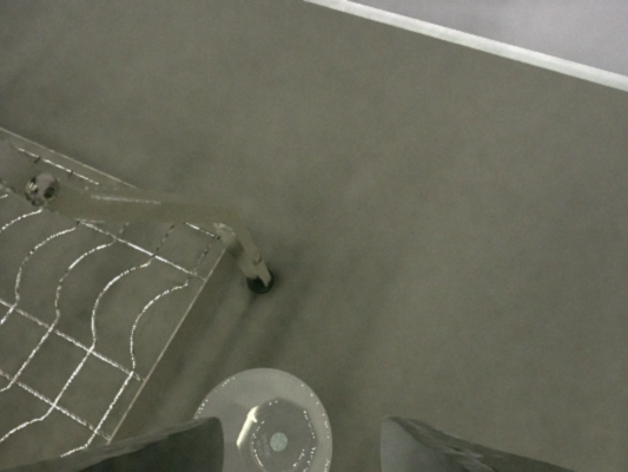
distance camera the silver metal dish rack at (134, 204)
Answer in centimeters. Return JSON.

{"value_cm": 16.7}

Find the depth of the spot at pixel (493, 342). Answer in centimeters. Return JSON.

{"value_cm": 34.5}

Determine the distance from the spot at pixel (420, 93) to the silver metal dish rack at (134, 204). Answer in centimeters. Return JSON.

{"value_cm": 37.5}

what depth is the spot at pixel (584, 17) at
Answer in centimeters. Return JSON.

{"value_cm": 43.6}

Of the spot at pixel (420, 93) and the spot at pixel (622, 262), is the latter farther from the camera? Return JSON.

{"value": false}

